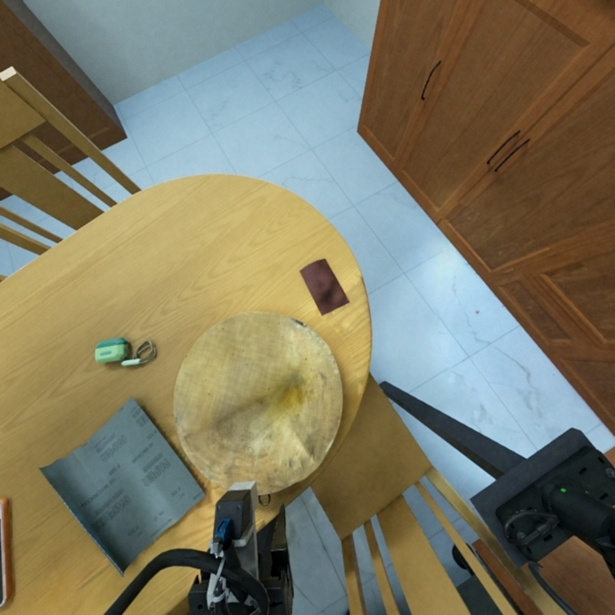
1. Check whether the width of the round wooden cutting board seen at (251, 386) is under 400 millimeters.
[a] Yes [b] No
a
2. Width of the brown sandpaper sheet seen at (323, 293) greater than 34 millimeters?
[a] No [b] Yes
b
3. Which is at less depth: the round wooden cutting board seen at (251, 386) or the chair seen at (54, 196)?
[a] the round wooden cutting board [b] the chair
a
